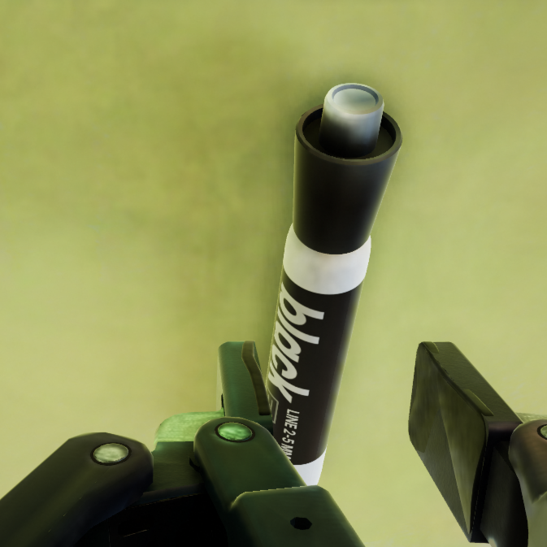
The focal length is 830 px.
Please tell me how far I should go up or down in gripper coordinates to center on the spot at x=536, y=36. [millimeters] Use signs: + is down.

-66

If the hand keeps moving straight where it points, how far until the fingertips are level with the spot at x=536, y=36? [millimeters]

6

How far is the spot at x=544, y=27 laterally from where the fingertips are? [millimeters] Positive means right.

34

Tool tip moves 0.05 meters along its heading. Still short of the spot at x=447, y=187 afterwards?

No.

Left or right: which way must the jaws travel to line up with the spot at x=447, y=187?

right

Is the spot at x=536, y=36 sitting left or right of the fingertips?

right

